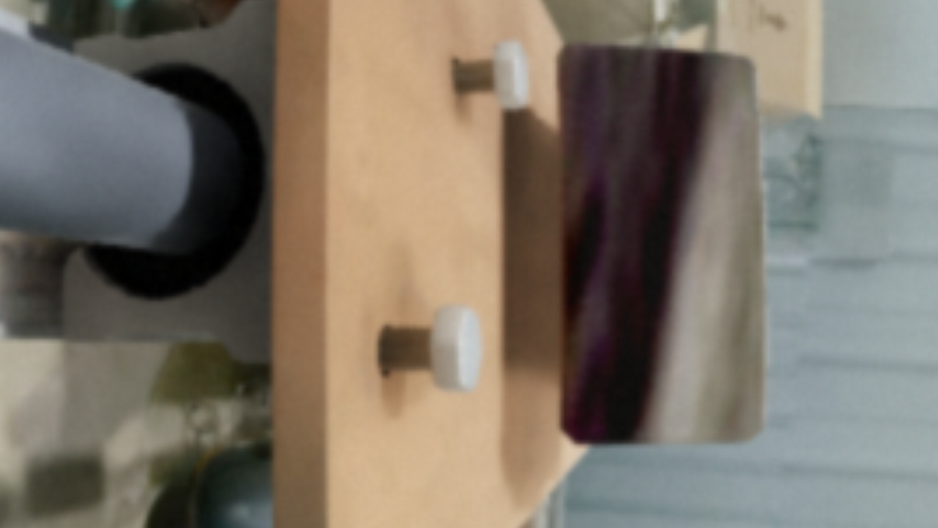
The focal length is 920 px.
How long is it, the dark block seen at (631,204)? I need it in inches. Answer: 3.1
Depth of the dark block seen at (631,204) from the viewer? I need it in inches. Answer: 6.8
